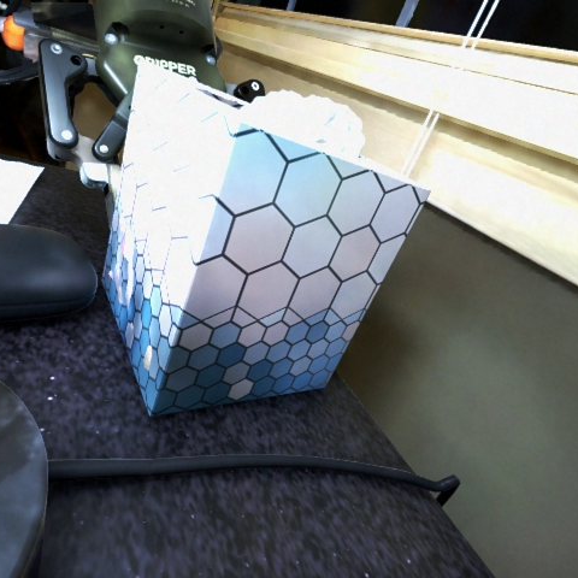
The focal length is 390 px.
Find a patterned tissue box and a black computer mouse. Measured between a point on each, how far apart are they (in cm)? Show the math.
Patterned tissue box: pixel (207, 234), depth ≈ 13.4 cm
Black computer mouse: pixel (53, 264), depth ≈ 18.8 cm
Gap in the image plane ≈ 8.7 cm
Depth gap = 18.8 - 13.4 = 5.4 cm
Total distance = √(gap in the image plane² + depth gap²) = √(8.7² + 5.4²) = 10.2 cm
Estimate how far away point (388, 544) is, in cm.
16.4
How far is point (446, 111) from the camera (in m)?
0.292
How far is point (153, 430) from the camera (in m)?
0.167
